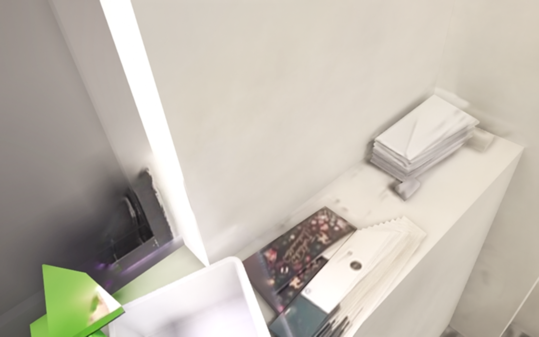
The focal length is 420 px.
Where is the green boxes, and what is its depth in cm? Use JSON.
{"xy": [81, 297], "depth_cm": 66.1}
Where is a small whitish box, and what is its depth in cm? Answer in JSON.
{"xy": [482, 142], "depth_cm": 102.6}
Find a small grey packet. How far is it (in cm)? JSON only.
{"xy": [406, 187], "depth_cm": 94.4}
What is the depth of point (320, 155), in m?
0.898
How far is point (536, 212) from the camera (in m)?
1.098
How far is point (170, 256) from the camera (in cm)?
86.6
